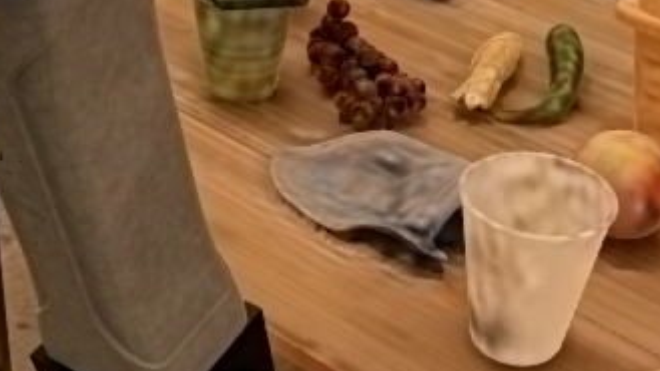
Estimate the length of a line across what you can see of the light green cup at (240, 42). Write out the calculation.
True span ~ 6.6 cm
Edges: (196, 33), (284, 51)
Apparent span = sqrt((284 - 196)**2 + (51 - 33)**2) = 90 px
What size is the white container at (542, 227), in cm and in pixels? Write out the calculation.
True span ~ 12.0 cm
Edges: (538, 152), (538, 362)
Apparent span = 362 - 152 = 210 px
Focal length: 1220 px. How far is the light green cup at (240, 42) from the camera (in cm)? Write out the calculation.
Distance from the camera = focal length * true span / apparent span = 1220 * 6.6 / 90 = 89.5 cm
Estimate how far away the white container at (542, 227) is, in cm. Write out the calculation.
Distance from the camera = focal length * true span / apparent span = 1220 * 12.0 / 210 = 69.7 cm
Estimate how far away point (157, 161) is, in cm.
40.4
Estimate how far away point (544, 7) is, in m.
1.136
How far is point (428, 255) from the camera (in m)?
0.757
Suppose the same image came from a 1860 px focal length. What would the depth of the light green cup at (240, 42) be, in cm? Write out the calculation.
Distance from the camera = focal length * true span / apparent span = 1860 * 6.6 / 90 = 136.4 cm
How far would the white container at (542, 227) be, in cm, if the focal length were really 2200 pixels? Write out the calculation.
Distance from the camera = focal length * true span / apparent span = 2200 * 12.0 / 210 = 125.7 cm
